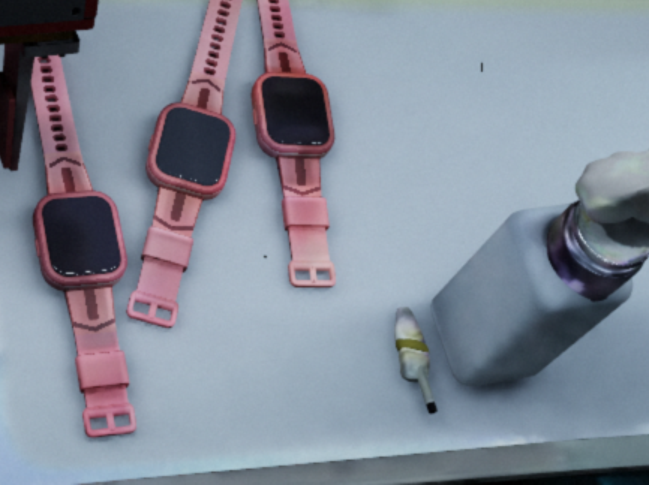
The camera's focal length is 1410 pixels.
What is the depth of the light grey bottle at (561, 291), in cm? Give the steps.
Physical span ≈ 7.0 cm
Endpoints: (497, 227), (596, 326)
Span in pixels = √((596 − 497)² + (326 − 227)²) = 140 px
Distance = focal length × physical span / span in pixels = 1410 × 7.0 / 140 = 70.5 cm
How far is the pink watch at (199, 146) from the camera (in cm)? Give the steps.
Physical span ≈ 4.5 cm
Endpoints: (151, 136), (232, 154)
Span in pixels = √((232 − 151)² + (154 − 136)²) = 83 px
Distance = focal length × physical span / span in pixels = 1410 × 4.5 / 83 = 76.4 cm
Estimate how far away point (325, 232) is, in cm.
77.1
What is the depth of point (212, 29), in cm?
81.3
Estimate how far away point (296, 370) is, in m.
0.727
